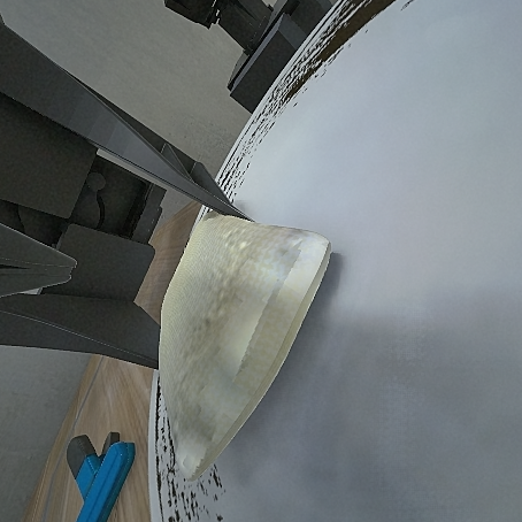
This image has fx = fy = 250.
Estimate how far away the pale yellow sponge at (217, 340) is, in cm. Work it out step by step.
Real span: about 7.5 cm
Endpoints: (172, 441), (271, 225)
Apparent span = sqrt((271 - 172)^2 + (441 - 225)^2) = 238 px
Depth = focal length * real span / apparent span = 250 * 7.5 / 238 = 7.9 cm
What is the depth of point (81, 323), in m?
0.117
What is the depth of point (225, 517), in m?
0.080
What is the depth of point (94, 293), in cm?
15.1
